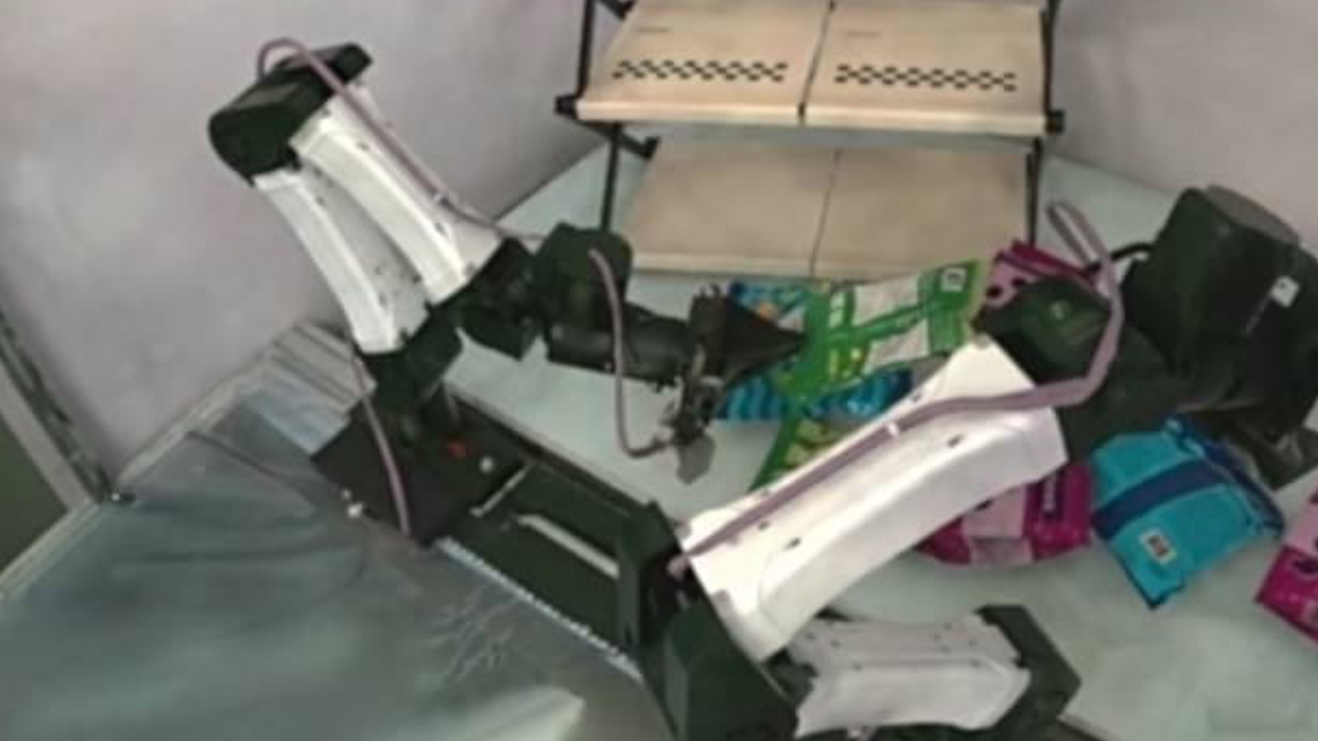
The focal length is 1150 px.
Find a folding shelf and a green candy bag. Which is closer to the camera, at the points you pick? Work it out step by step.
Folding shelf: pixel (872, 226), depth ≈ 129.5 cm
Green candy bag: pixel (861, 343), depth ≈ 93.3 cm
Compare the depths: 93.3 < 129.5
Closer to the camera: green candy bag
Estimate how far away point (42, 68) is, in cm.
87.5
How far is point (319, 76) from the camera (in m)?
0.81
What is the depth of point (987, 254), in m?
1.25
